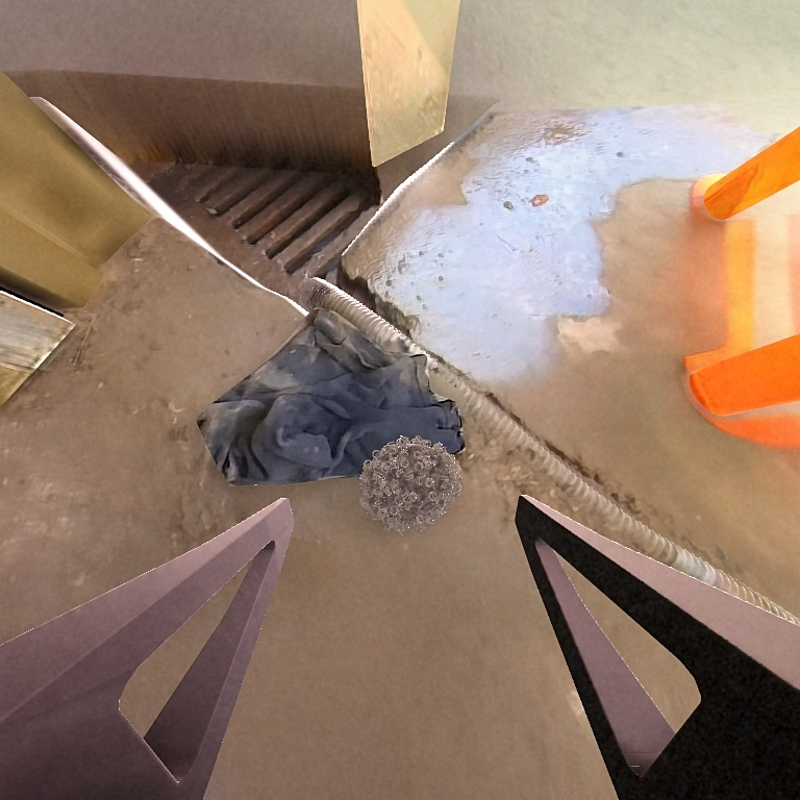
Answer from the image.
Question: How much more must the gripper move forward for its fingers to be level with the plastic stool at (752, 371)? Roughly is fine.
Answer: 0.11 meters

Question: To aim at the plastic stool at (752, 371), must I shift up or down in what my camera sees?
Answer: up

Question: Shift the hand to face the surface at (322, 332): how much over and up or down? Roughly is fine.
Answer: left 0.07 meters; up 0.05 meters

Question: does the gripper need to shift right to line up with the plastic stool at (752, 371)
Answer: yes

